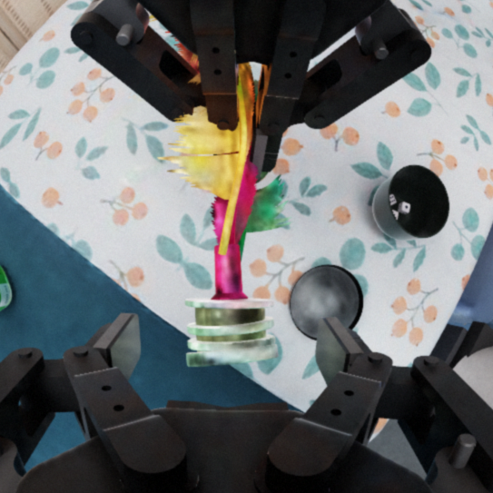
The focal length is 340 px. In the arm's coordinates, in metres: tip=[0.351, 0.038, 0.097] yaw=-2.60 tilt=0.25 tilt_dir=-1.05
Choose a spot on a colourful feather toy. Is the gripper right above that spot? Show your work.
Colourful feather toy: pixel (235, 212)
Spot straight below the gripper: (228, 329)
Error right in the image ≈ 0.002 m
Error up in the image ≈ 0.054 m
Image right, in the arm's axes = (cos(yaw), sin(yaw)) = (cos(-2.60), sin(-2.60)) = (-0.857, -0.516)
Image up, in the arm's axes = (-sin(yaw), cos(yaw)) = (0.516, -0.857)
Move = error right * image right + error up * image up = 0.002 * (-0.857, -0.516) + 0.054 * (0.516, -0.857) = (0.026, -0.047) m
Goal = tip + move = (0.351, 0.038) + (0.026, -0.047) = (0.377, -0.009) m
Length of the move = sqrt(0.026^2 + (-0.047)^2) = 0.054 m
Lined up (within 0.02 m)? 0.054 >= 0.02, so no
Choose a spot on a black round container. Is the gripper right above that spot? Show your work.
Black round container: pixel (429, 211)
Spot straight below the gripper: (228, 329)
Error right in the image ≈ 0.230 m
Error up in the image ≈ 0.096 m
Image right, in the arm's axes = (cos(yaw), sin(yaw)) = (cos(-2.60), sin(-2.60)) = (-0.857, -0.516)
Image up, in the arm's axes = (-sin(yaw), cos(yaw)) = (0.516, -0.857)
Move = error right * image right + error up * image up = 0.230 * (-0.857, -0.516) + 0.096 * (0.516, -0.857) = (-0.148, -0.201) m
Goal = tip + move = (0.351, 0.038) + (-0.148, -0.201) = (0.203, -0.163) m
Length of the move = sqrt((-0.148)^2 + (-0.201)^2) = 0.250 m
Lined up (within 0.02 m)? 0.250 >= 0.02, so no
